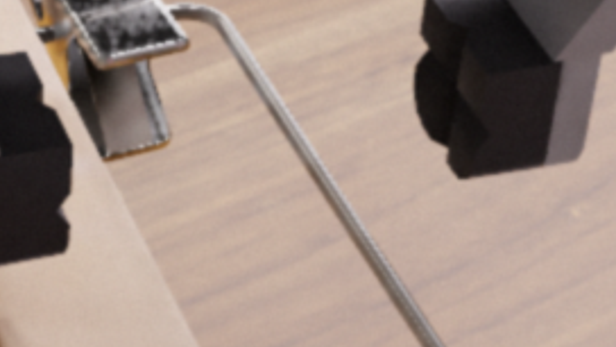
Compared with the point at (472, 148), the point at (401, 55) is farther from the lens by 0.272 meters.
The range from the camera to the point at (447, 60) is 0.303 meters.
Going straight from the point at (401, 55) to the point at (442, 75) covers 0.265 meters.
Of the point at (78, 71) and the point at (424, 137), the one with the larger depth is the point at (424, 137).
